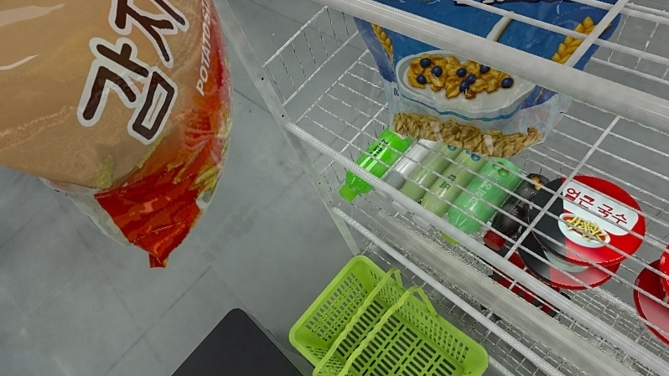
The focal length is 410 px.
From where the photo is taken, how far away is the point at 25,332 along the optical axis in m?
1.31

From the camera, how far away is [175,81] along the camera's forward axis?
0.488 ft

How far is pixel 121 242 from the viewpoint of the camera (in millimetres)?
214

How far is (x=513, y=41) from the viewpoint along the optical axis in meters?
0.37

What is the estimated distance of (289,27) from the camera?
172.4cm

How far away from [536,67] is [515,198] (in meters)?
0.53

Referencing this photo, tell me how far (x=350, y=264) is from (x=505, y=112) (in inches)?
24.11

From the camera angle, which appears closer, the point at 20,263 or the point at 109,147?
the point at 109,147

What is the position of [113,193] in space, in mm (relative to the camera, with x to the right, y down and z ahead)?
(-96, 3, 173)

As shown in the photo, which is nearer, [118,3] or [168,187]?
[118,3]

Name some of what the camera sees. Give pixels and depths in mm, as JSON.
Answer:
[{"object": "snack rack", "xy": [605, 97], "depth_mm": 191}]

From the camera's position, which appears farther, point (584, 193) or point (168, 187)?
point (584, 193)

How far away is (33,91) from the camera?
0.347 feet

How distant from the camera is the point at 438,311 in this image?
1039mm

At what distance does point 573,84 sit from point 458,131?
283 millimetres

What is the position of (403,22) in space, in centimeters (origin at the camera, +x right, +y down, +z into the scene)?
(4.0, -9.7, 24.6)

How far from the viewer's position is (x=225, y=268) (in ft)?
4.08

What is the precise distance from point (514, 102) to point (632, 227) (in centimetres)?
28.0
